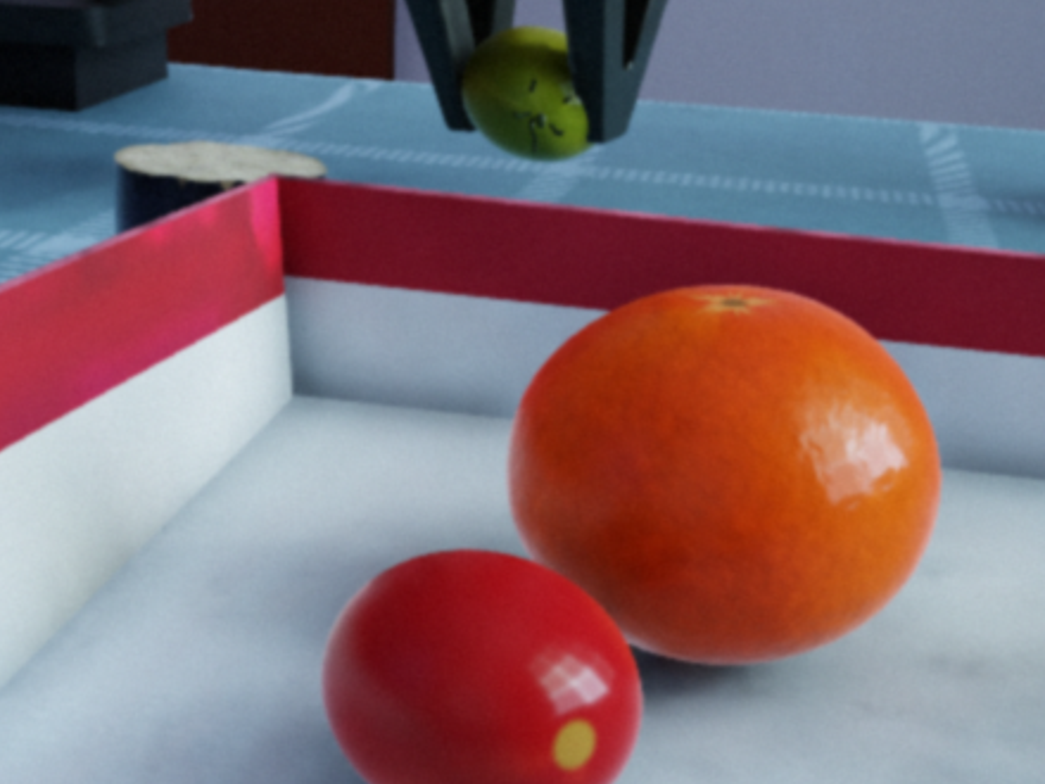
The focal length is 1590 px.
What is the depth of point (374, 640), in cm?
12.5
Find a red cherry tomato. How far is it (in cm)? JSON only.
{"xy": [442, 732], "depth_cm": 12.0}
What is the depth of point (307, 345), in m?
0.230
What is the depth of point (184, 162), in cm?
24.2
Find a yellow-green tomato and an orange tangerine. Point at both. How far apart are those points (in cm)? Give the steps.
Yellow-green tomato: pixel (530, 110), depth ≈ 32.0 cm
Orange tangerine: pixel (756, 438), depth ≈ 14.4 cm
Gap across the image ≈ 5.7 cm
Depth gap = 32.0 - 14.4 = 17.6 cm
Total distance = √(gap across the image² + depth gap²) = √(5.7² + 17.6²) = 18.5 cm
